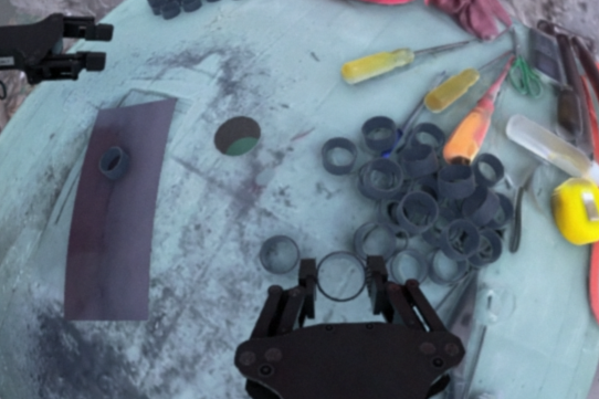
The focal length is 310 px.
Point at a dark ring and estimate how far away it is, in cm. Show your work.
Pixel: (330, 256)
Edges: (341, 251), (341, 302)
Size in the image = 302 - 251 = 51 px
Real size ~ 3.0 cm
Depth = focal length * real size / size in the image = 310 * 3.0 / 51 = 18.2 cm
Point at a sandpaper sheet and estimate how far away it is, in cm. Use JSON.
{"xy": [107, 269], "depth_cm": 21.8}
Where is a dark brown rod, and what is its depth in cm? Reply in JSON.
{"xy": [589, 63], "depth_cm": 29.6}
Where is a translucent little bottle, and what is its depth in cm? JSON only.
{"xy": [563, 153], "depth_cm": 25.3}
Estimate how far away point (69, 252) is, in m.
0.22
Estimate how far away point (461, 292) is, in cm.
22.7
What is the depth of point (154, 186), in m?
0.25
